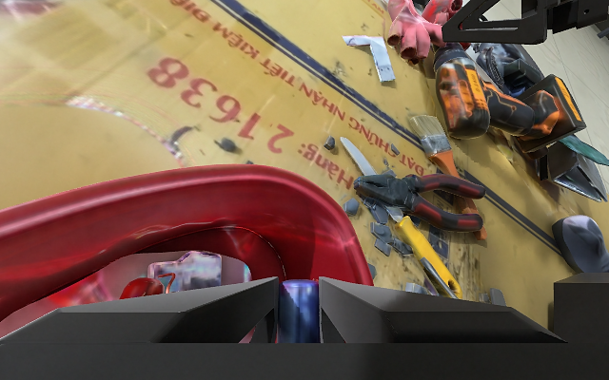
Of point (x=373, y=270) and the paint brush at (x=427, y=133), nearest the camera position is point (x=373, y=270).
As the crow flies, the yellow handled knife at (x=419, y=240) to the pink glove at (x=411, y=28) is 35cm.
The yellow handled knife at (x=419, y=240) appears at a camera distance of 24cm.
The z-distance from the camera to the pink glove at (x=411, y=28) is 37cm.
Looking at point (x=166, y=324) and point (x=584, y=296), the camera sits closer to point (x=166, y=324).
Of point (x=304, y=219) and point (x=464, y=155), the one nearer the lens is point (x=304, y=219).
From the viewpoint of this photo, point (x=21, y=126) is 14cm away.
